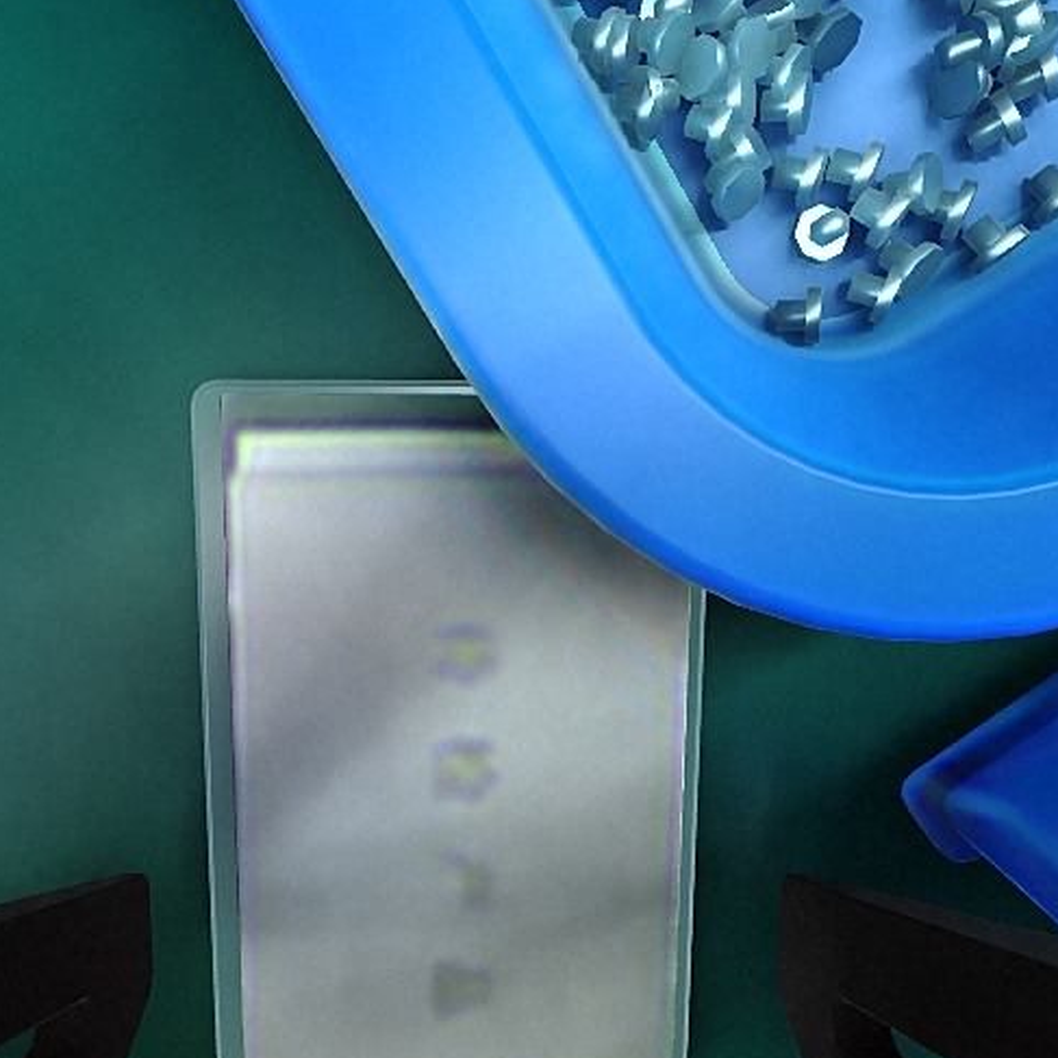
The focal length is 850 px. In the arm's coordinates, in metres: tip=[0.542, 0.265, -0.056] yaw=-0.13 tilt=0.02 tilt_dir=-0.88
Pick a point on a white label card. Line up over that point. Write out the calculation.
White label card: pixel (520, 917)
Spot straight below the gripper: (465, 903)
Offset right in the image ≈ 0.007 m
Offset up in the image ≈ -0.002 m
Image right, in the arm's axes = (cos(yaw), sin(yaw)) = (cos(-0.13), sin(-0.13)) = (0.992, -0.130)
Image up, in the arm's axes = (-sin(yaw), cos(yaw)) = (0.130, 0.992)
Move = offset right · image right + offset up · image up = 0.007 · (0.992, -0.130) + (-0.002) · (0.130, 0.992) = (0.007, -0.003) m
Goal = tip + move = (0.542, 0.265) + (0.007, -0.003) = (0.549, 0.262) m
Length of the move = √(0.007² + (-0.003)²) = 0.008 m
Lined up before the move (within 0.02 m)? 0.008 < 0.02, so yes
